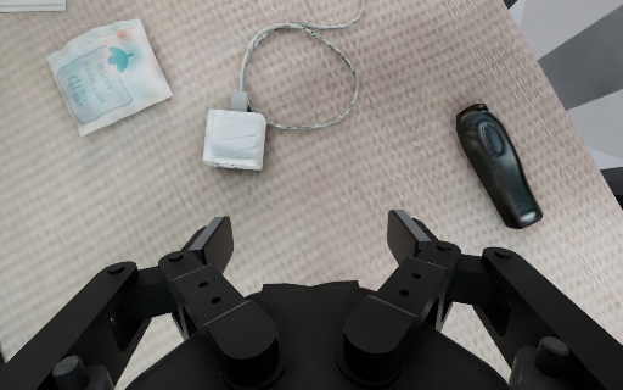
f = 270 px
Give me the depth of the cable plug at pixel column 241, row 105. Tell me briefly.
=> About 25.9 cm.
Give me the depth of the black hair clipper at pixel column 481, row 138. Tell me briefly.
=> About 25.1 cm.
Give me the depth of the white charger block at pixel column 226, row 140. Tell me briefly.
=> About 24.6 cm.
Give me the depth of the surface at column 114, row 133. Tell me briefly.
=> About 27.2 cm.
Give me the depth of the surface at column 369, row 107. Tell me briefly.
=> About 27.9 cm.
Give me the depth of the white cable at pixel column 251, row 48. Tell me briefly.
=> About 26.7 cm.
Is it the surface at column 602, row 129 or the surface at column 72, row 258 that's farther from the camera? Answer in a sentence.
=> The surface at column 602, row 129, it's more distant.
